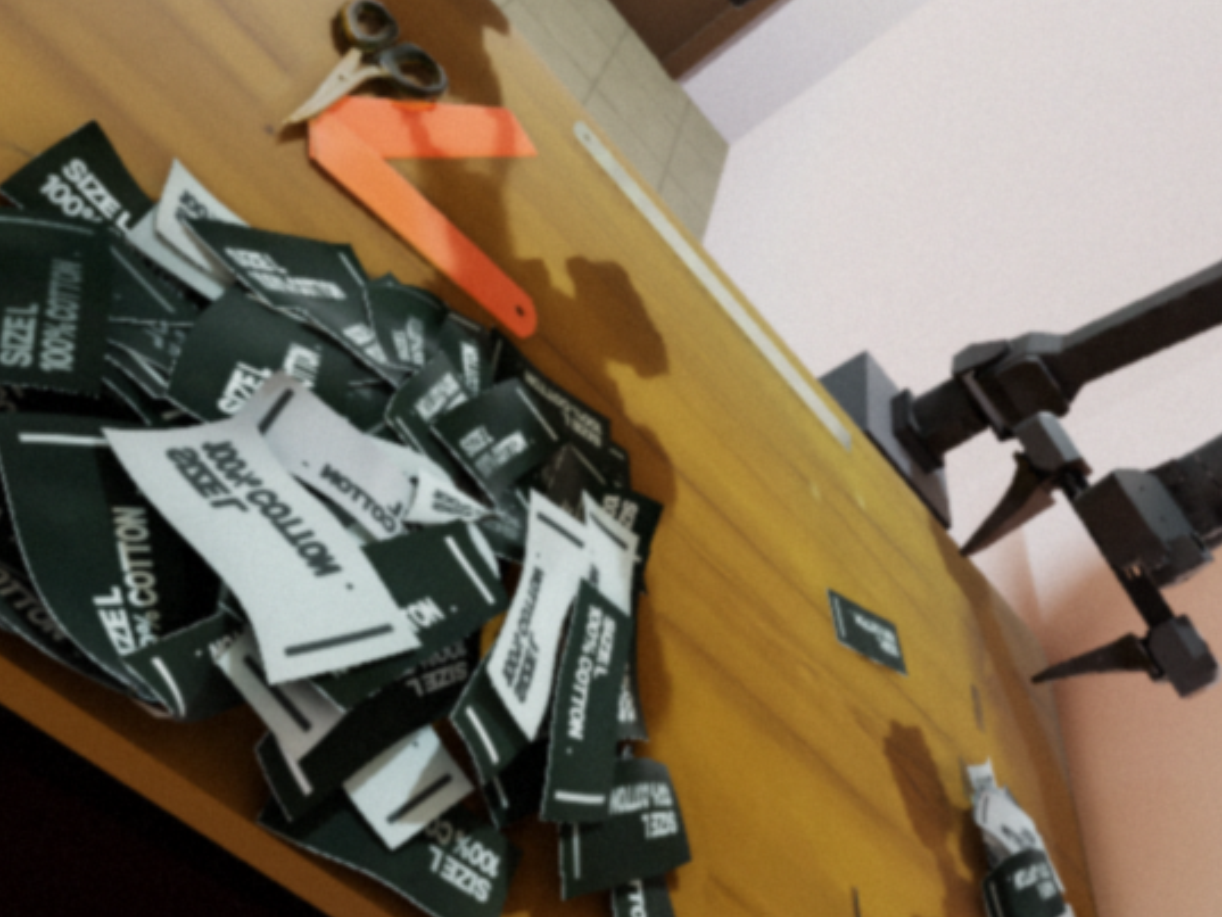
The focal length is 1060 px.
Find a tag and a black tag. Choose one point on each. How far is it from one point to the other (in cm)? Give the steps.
Tag: pixel (294, 558), depth ≈ 32.7 cm
Black tag: pixel (852, 633), depth ≈ 70.9 cm
Difference across the image ≈ 24.5 cm
Depth difference = 70.9 - 32.7 = 38.2 cm
Distance = √(difference across the image² + depth difference²) = √(24.5² + 38.2²) = 45.4 cm
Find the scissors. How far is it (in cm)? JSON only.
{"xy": [340, 85], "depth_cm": 53.6}
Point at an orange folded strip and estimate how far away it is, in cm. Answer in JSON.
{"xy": [342, 153], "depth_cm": 51.8}
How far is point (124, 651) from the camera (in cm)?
28.8
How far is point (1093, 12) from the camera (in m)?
2.25
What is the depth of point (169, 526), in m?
0.32
